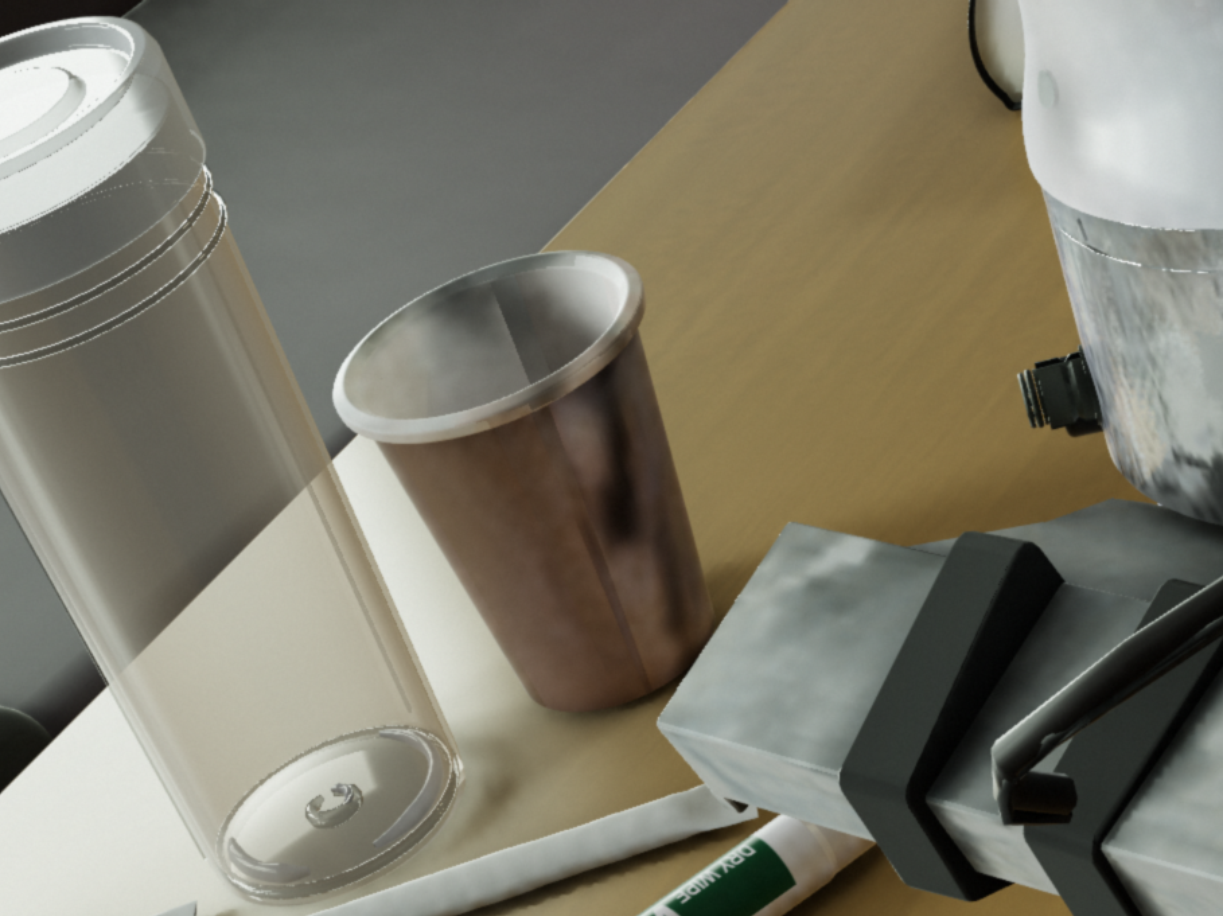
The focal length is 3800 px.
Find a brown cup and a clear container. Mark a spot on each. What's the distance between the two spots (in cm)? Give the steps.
Brown cup: at (580, 581), depth ≈ 87.9 cm
Clear container: at (246, 556), depth ≈ 82.9 cm
Offset in the image plane ≈ 7.2 cm
Depth offset = 87.9 - 82.9 = 5.0 cm
Total distance = sqrt(offset in the image plane^2 + depth offset^2) = sqrt(7.2^2 + 5.0^2) = 8.8 cm
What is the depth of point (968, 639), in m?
0.489
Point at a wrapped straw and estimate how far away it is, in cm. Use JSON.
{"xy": [498, 874], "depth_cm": 85.1}
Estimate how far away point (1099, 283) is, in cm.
50.4
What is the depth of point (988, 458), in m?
0.939
